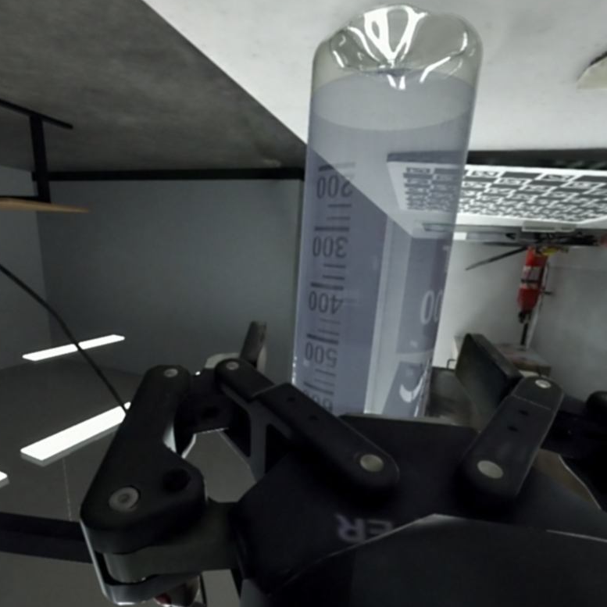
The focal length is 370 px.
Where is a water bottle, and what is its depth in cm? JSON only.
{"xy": [385, 97], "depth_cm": 14.0}
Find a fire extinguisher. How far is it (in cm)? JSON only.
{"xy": [529, 277], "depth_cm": 165.2}
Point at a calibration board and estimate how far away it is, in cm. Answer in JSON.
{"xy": [488, 195], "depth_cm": 46.4}
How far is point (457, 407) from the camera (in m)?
1.227
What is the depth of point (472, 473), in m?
0.078
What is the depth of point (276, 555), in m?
0.067
